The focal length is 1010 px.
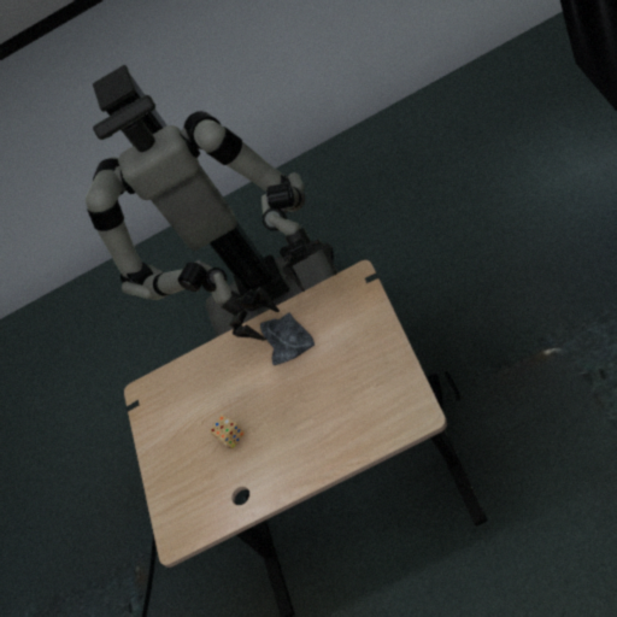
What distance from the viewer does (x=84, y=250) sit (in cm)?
441.9

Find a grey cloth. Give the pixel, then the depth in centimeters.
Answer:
(286, 345), 274.5 centimeters

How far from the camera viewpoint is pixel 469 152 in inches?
151.24

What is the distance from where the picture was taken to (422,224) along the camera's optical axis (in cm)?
373.5

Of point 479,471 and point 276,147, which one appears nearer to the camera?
point 479,471

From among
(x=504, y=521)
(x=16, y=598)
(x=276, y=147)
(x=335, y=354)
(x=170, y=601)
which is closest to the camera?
(x=335, y=354)

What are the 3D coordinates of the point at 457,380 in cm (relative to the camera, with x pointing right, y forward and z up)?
(48.5, 330.8, -23.4)

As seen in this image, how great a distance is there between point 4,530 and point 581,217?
2350mm

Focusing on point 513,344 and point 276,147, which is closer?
point 513,344

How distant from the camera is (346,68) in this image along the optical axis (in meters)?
4.401

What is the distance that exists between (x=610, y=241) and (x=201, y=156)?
1.885 meters

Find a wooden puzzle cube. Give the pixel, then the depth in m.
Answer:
[223,435], 2.614 m

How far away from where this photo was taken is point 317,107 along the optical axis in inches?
170.53

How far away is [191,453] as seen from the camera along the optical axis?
8.847 feet

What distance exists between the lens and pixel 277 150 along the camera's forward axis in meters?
4.283

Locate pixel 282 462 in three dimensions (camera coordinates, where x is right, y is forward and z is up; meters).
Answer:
(-0.066, 2.567, -0.389)

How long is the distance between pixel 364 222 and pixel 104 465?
1324 millimetres

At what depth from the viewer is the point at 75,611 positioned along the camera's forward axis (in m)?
3.397

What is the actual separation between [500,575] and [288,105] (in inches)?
91.73
